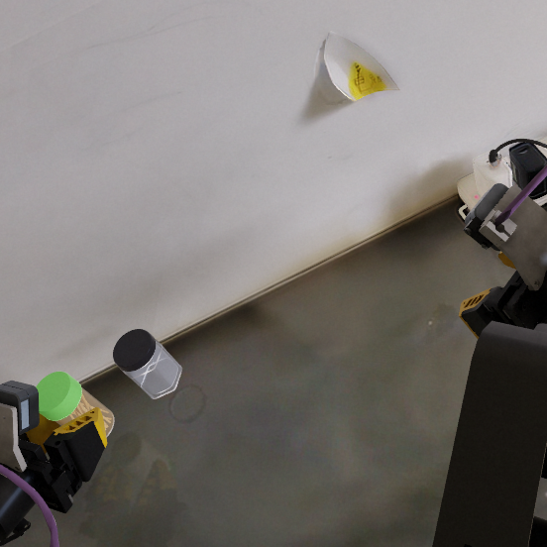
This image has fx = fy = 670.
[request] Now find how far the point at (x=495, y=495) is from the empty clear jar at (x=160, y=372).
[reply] 23.8 in
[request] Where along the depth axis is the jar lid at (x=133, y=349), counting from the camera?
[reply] 30.9 in
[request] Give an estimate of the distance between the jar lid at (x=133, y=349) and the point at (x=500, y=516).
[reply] 23.8 in
